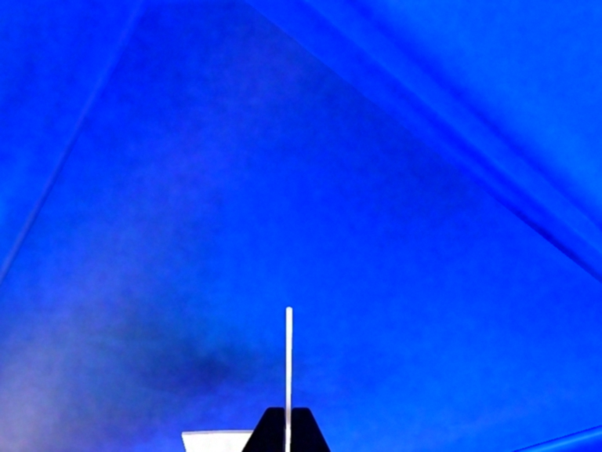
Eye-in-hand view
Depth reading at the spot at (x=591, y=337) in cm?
10.8

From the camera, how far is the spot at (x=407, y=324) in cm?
10.5

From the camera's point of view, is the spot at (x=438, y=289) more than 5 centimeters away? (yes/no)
yes

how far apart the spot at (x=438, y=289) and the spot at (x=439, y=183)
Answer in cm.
3.0

